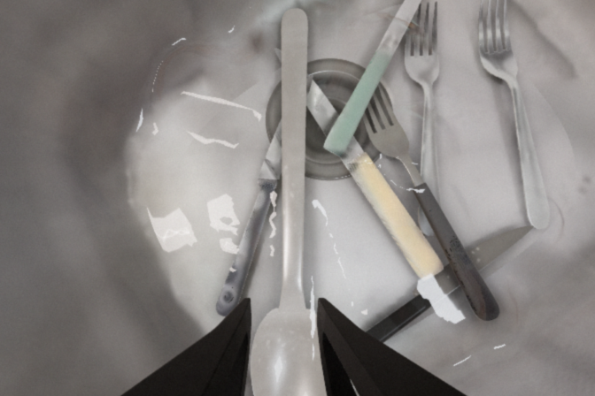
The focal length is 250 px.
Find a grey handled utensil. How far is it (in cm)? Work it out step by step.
Position in the image: (222, 305)
Edges: (220, 315), (230, 285)
Apparent size = sqrt((230 - 220)^2 + (315 - 285)^2) = 32 px
Real size ≈ 2.2 cm
Distance from the camera = focal length * real size / apparent size = 250 * 2.2 / 32 = 17.2 cm
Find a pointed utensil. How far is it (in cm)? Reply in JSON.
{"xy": [407, 8], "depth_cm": 18.0}
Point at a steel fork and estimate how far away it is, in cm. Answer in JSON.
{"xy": [528, 155], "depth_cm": 17.5}
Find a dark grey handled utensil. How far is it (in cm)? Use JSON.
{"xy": [494, 311], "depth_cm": 15.8}
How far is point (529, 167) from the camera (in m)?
0.175
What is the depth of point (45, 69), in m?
0.139
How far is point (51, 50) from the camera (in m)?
0.137
